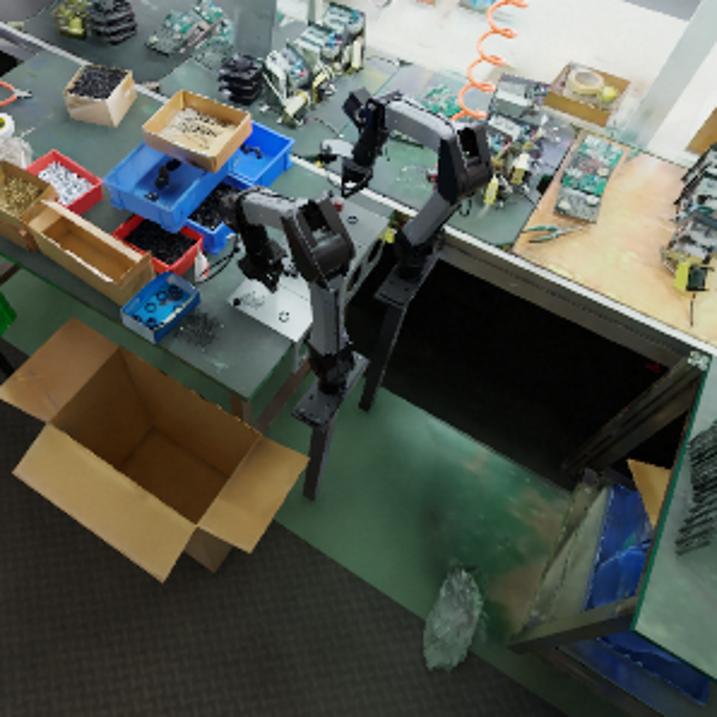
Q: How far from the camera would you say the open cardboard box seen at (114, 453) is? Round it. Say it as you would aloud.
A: one hundred eighty-nine centimetres
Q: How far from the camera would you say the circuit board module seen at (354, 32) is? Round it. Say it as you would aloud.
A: one hundred eighty-eight centimetres
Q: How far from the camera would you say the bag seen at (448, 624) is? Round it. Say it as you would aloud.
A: one hundred seventy-one centimetres
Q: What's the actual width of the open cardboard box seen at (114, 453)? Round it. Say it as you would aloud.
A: forty-three centimetres
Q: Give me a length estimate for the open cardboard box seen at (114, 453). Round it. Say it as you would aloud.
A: seventy-six centimetres
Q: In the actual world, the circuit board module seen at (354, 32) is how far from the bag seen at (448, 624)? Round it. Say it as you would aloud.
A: one hundred eighty-four centimetres
